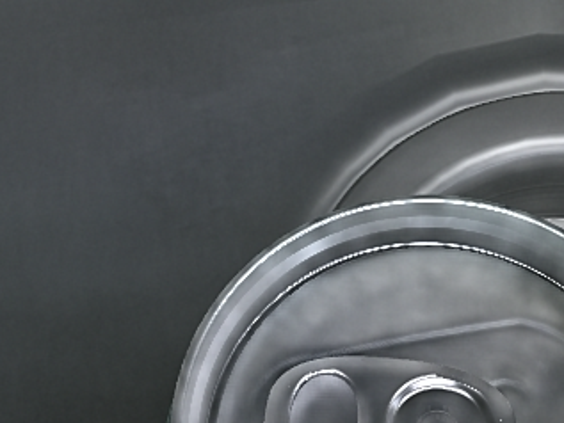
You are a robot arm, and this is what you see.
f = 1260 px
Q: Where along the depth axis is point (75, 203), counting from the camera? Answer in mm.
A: ~255mm.
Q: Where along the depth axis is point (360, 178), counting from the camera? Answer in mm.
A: ~259mm.
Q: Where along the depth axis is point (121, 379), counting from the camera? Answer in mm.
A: ~238mm.
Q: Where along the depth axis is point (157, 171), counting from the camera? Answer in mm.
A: ~258mm.
